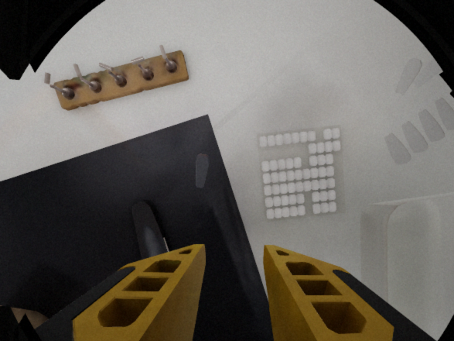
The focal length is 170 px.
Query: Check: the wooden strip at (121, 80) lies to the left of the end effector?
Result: Yep.
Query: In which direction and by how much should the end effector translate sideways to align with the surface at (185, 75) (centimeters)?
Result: Left: 4.4 centimetres.
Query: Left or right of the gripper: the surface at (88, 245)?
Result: Left.
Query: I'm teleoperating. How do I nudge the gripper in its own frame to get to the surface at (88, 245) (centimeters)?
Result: Left: 14.2 centimetres, down: 4.8 centimetres, forward: 5.8 centimetres.
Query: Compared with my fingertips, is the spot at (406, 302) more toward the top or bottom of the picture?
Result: Bottom.
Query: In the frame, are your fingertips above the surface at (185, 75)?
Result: Nope.
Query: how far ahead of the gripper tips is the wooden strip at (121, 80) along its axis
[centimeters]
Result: ~9.7 centimetres.
